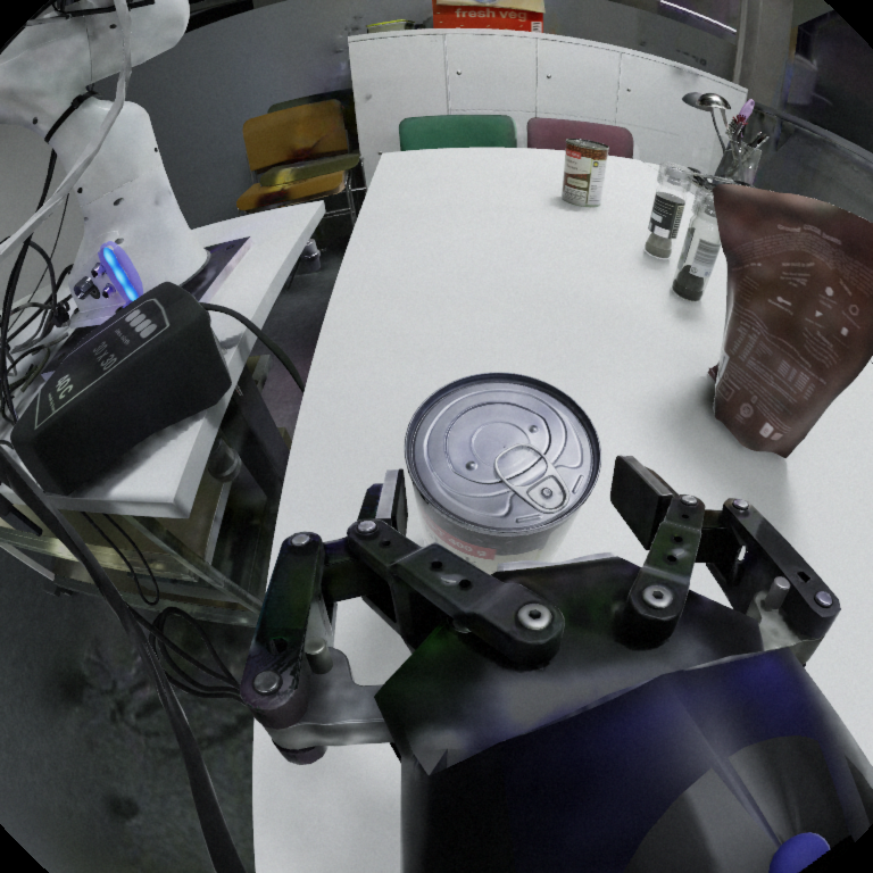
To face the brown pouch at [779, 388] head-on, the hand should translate 22.9 cm to the right and 2.9 cm up.
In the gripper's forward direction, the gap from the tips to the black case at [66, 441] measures 5.0 cm.
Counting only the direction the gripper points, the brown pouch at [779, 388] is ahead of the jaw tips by 6.9 cm.
